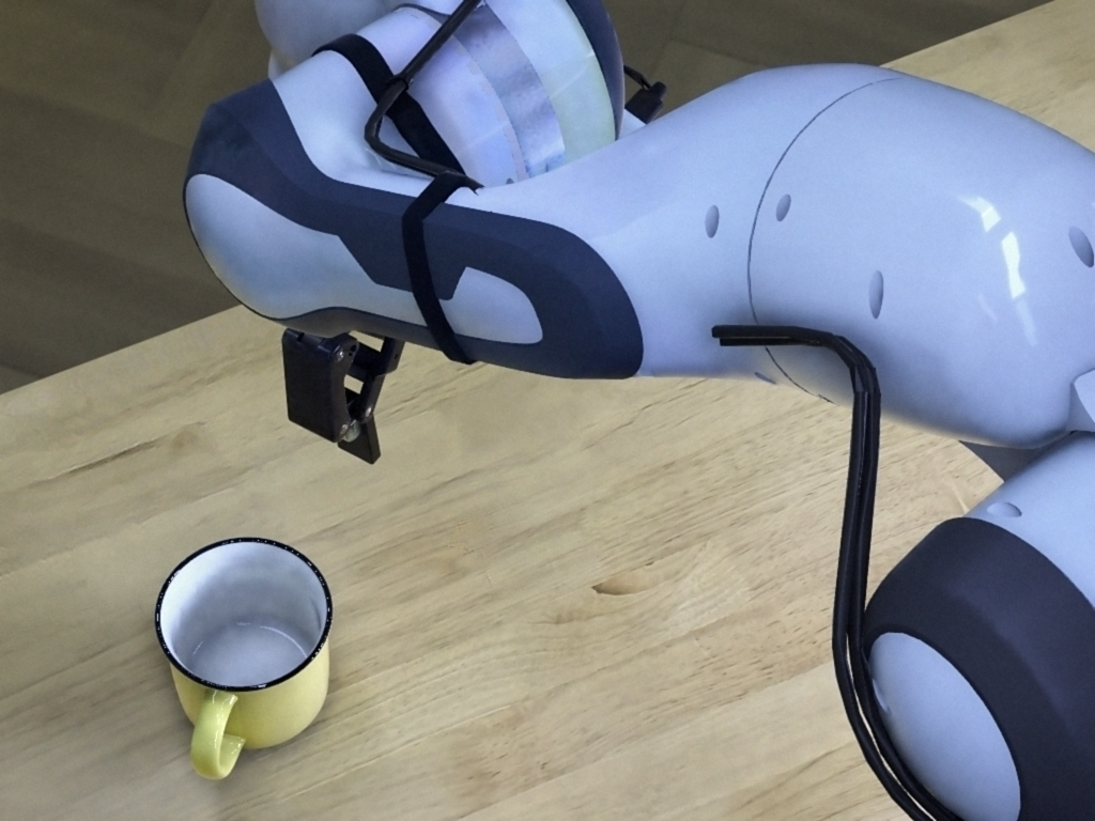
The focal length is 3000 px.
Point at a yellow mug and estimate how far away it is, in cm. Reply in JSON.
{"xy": [256, 607], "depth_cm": 170.1}
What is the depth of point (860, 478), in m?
0.898
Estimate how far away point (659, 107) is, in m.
1.337
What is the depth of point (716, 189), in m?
0.968
